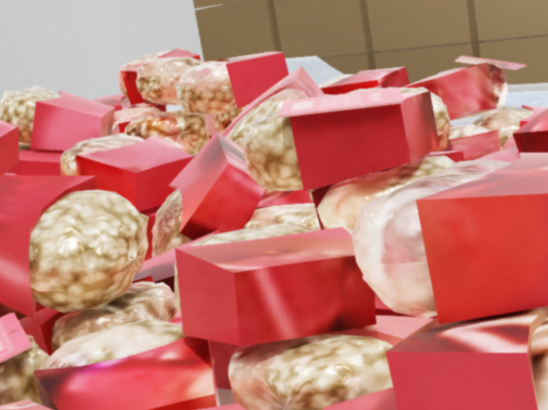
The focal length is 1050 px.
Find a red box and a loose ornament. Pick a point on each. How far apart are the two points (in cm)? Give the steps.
Red box: pixel (305, 106), depth ≈ 48.4 cm
Loose ornament: pixel (407, 239), depth ≈ 30.4 cm
Difference across the image ≈ 6.5 cm
Depth difference = 48.4 - 30.4 = 18.0 cm
Straight-line distance = sqrt(difference across the image^2 + depth difference^2) = sqrt(6.5^2 + 18.0^2) = 19.1 cm
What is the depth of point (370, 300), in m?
0.408
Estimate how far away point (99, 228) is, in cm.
49.7
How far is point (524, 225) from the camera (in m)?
0.285
